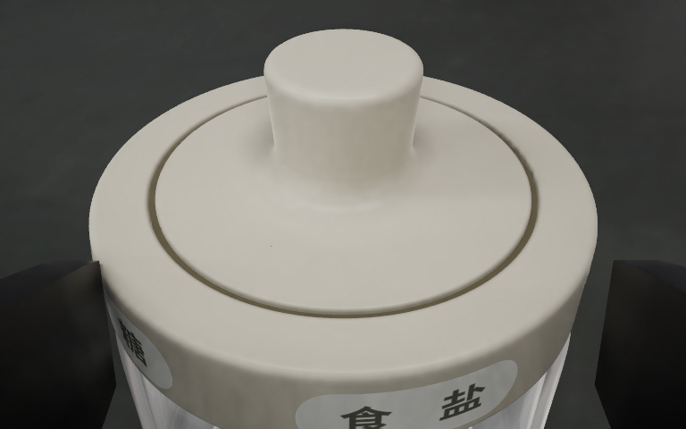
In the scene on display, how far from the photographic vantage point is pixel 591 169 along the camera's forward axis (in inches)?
9.93

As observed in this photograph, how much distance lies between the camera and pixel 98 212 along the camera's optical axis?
0.332ft

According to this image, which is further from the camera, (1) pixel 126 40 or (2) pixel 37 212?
(1) pixel 126 40

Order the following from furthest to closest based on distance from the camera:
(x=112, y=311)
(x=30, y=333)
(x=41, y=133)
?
(x=41, y=133)
(x=112, y=311)
(x=30, y=333)

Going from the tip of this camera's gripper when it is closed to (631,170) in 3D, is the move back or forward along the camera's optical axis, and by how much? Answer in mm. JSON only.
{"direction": "forward", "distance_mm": 157}

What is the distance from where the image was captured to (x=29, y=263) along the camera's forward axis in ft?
0.693

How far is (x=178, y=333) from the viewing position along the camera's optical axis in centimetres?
8.3

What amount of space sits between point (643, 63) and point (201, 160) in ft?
0.908

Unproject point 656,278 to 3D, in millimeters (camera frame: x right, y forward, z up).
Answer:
(37, 80, -8)

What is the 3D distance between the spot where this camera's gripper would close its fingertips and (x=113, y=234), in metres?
0.037

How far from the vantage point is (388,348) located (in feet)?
0.264

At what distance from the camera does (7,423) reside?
7.0 centimetres

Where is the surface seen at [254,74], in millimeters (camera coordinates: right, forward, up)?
(-41, 312, 65)

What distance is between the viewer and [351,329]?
8.3 cm

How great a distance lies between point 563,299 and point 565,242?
0.011 m

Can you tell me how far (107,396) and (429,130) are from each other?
2.62 inches

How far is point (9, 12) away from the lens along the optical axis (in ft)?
1.210

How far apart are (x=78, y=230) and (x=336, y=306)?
0.537 feet

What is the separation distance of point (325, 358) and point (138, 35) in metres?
0.306

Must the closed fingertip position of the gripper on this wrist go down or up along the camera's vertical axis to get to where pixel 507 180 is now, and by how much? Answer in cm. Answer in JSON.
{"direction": "up", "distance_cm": 2.1}

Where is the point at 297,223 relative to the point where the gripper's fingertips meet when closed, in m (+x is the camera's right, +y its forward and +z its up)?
(-0.008, 0.001, 0.014)

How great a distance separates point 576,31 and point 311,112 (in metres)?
0.301

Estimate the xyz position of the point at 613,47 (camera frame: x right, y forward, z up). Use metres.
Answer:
(0.134, 0.335, 0.083)

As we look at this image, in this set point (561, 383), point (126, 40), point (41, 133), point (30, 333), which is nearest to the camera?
point (30, 333)

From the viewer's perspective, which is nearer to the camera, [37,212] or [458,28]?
[37,212]

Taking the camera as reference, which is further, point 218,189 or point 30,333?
point 218,189

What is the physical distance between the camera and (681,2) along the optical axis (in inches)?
15.07
